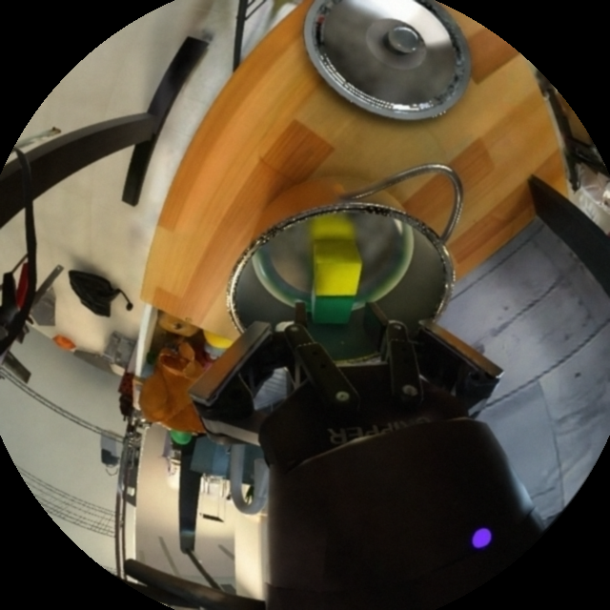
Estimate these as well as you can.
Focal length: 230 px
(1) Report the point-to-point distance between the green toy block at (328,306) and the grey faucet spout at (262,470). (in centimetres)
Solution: 23.7 cm.
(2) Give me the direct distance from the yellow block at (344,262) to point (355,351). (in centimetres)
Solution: 7.4 cm.
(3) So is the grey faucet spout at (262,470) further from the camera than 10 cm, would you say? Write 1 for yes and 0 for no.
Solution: 1
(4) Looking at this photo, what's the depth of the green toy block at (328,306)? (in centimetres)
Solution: 16.9 cm.
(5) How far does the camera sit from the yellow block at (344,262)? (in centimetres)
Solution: 14.0 cm.
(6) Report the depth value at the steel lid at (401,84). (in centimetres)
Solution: 7.6 cm.
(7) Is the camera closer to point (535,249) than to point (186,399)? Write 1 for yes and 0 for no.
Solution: 1
